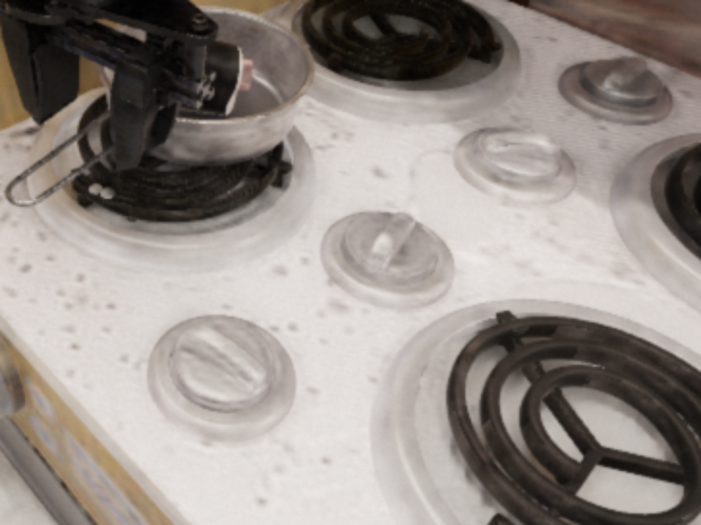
Q: Using depth, how far is the stove knob at (215, 371) from the spot at (128, 276)? Spell it out.
A: sixty-four millimetres
Q: Estimate depth: the spot at (107, 151). Spell it out.
A: two hundred ninety-seven millimetres
Q: Tell me whether the spot at (128, 276) is closer to the camera than the spot at (176, 64). Return a boolean.
A: false
Q: Tell me the distance between the camera and the stove knob at (215, 371). Spell it out.
A: two hundred seventy-four millimetres
Q: Compute the depth of the spot at (107, 33) in camera coordinates. Spell it out.
A: two hundred sixty-four millimetres
Q: I need to know: is the spot at (165, 454) nearer the camera than the spot at (327, 334) is? Return a boolean.
A: true
